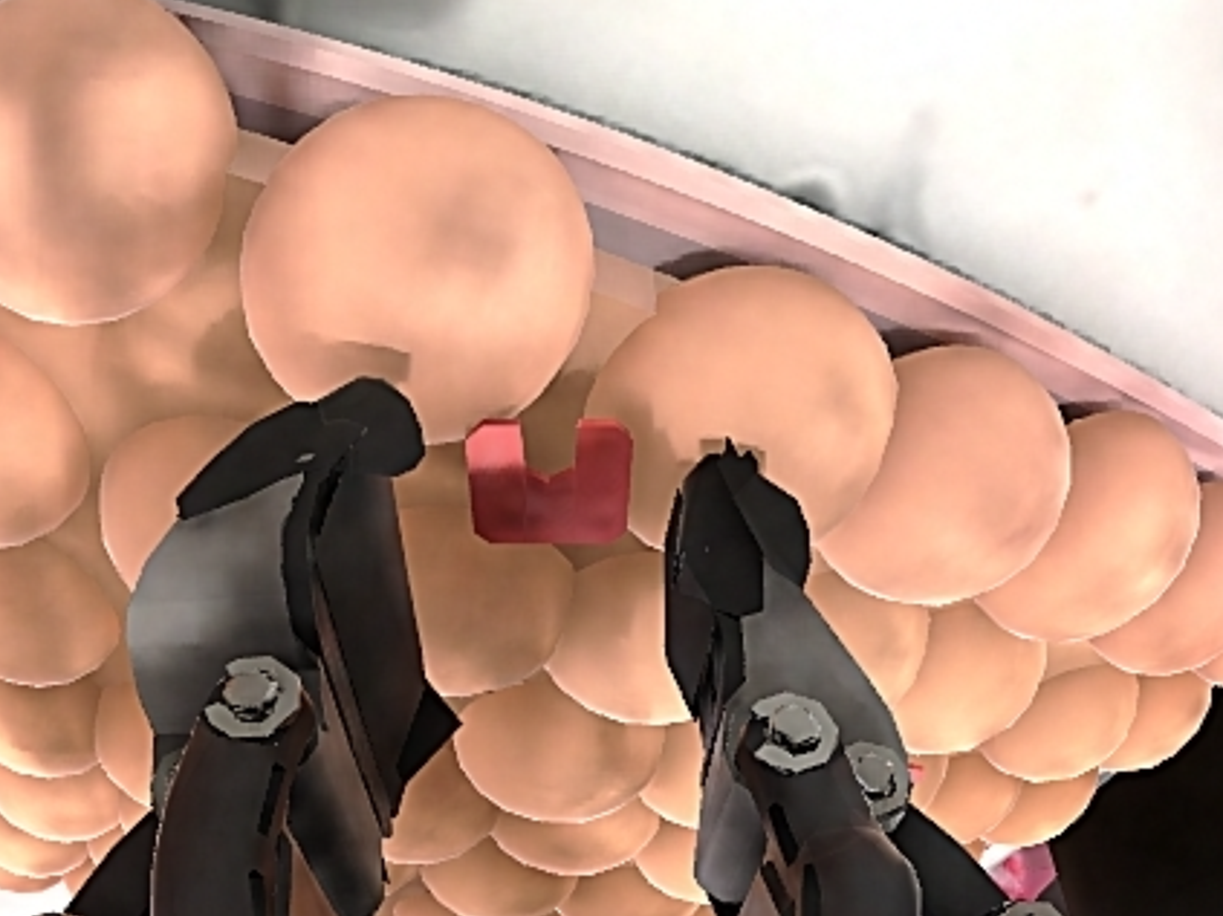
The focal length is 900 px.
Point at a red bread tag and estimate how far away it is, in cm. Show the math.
Pixel: (582, 504)
Endpoints: (468, 481), (629, 481)
Size in the image = 629 - 468 = 161 px
Actual size ≈ 2.3 cm
Depth = focal length * actual size / size in the image = 900 * 2.3 / 161 = 12.9 cm
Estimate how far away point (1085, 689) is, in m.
0.192
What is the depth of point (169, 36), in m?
0.099
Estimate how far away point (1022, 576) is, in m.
0.153
